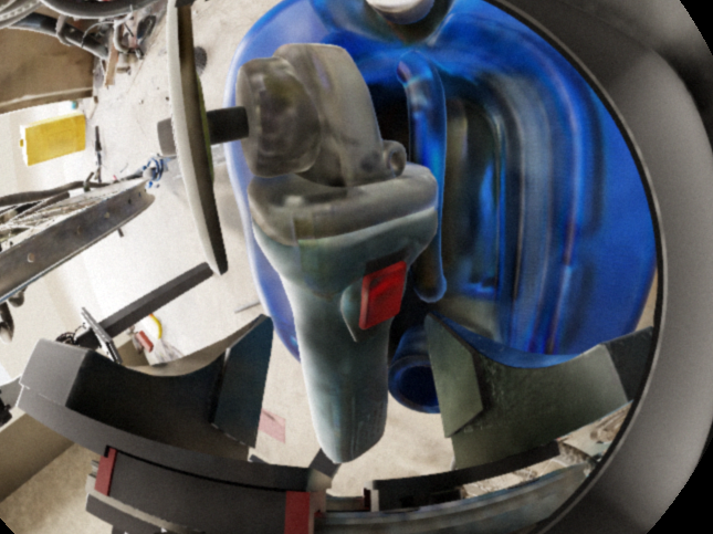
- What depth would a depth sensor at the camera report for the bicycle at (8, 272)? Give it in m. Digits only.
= 0.103
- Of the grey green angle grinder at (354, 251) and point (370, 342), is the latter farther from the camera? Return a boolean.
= true
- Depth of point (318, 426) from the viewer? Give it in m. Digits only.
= 0.183
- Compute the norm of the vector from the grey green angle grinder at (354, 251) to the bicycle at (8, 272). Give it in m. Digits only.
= 0.249
